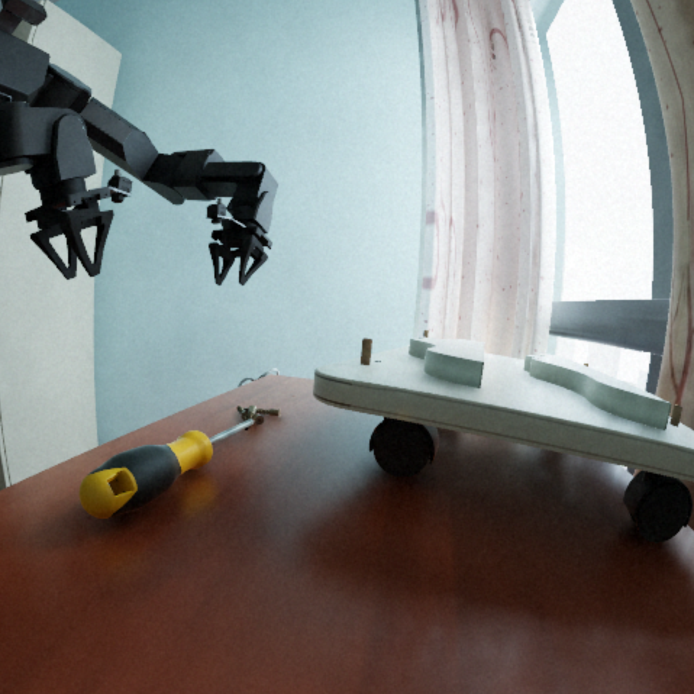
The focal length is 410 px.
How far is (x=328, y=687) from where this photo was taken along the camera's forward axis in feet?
0.321

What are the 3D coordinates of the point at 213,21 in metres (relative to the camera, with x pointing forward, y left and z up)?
(1.313, 0.465, 1.423)

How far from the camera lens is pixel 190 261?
55.21 inches

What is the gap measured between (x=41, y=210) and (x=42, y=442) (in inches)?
46.50

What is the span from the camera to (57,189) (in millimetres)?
353

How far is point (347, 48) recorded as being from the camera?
1281mm

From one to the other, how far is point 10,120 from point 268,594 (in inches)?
18.77

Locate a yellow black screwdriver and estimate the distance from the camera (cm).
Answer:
(131,486), 17.6 cm

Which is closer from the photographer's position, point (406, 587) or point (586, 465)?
point (406, 587)

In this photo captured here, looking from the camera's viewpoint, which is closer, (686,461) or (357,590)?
(357,590)

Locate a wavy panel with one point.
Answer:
(586, 377)

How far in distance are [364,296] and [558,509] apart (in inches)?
44.61

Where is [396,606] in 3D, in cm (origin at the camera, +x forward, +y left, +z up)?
(14.5, -2.4, -10.5)

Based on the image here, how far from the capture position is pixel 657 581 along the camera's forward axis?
0.162 meters

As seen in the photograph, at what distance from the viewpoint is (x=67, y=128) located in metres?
0.334

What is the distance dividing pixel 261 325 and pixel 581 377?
1194 millimetres

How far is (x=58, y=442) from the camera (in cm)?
122.7

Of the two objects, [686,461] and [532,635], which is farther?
[686,461]

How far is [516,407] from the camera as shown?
8.52 inches
